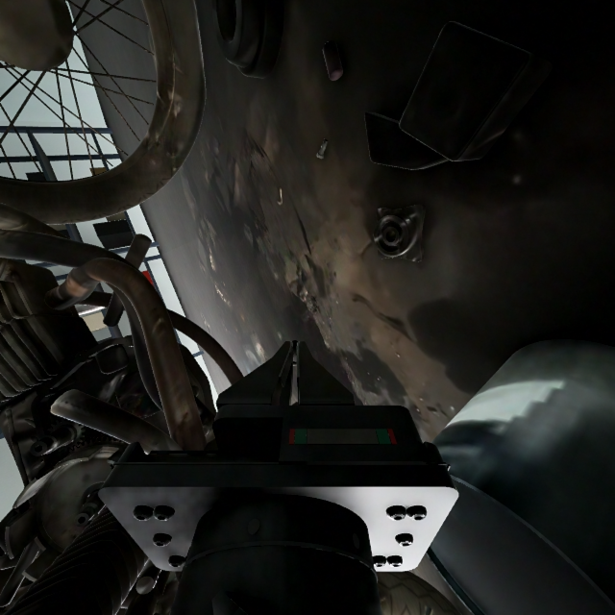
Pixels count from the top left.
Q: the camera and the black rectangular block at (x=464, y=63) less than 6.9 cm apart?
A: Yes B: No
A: B
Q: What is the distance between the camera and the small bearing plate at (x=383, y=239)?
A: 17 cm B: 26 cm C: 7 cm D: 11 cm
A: B
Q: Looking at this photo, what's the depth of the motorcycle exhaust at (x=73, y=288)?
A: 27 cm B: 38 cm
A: A
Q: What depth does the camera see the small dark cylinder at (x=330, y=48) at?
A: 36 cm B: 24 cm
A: B
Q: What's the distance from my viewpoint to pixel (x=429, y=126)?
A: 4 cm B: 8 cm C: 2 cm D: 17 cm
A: D
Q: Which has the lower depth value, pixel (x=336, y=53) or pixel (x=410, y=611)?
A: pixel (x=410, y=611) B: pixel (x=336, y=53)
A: B
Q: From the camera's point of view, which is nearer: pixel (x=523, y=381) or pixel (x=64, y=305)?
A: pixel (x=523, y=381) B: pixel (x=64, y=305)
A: A
